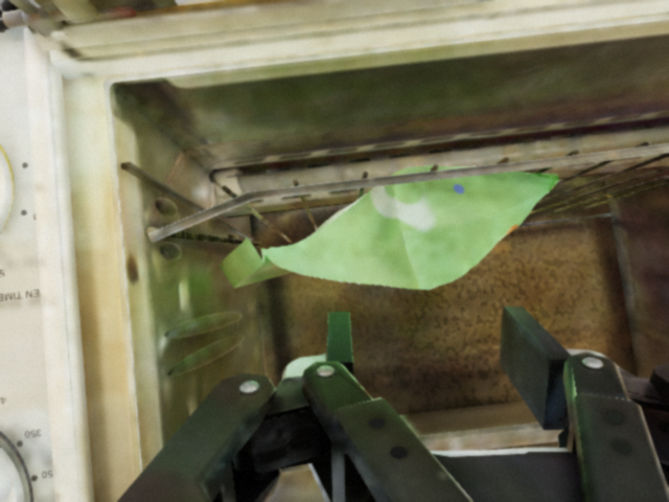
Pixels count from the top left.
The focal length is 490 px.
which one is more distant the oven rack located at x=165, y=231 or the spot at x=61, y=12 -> Between the spot at x=61, y=12 and the oven rack located at x=165, y=231, the one that lies farther from the camera is the oven rack located at x=165, y=231.
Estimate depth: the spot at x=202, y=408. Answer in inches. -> The spot at x=202, y=408 is at a depth of 4in.
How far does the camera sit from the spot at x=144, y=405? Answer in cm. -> In camera coordinates, the spot at x=144, y=405 has a depth of 13cm.
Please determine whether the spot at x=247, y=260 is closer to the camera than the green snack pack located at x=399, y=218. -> No.
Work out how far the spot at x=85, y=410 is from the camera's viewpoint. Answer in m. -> The camera is separated from the spot at x=85, y=410 by 0.12m.
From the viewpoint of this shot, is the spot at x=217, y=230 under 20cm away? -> No.
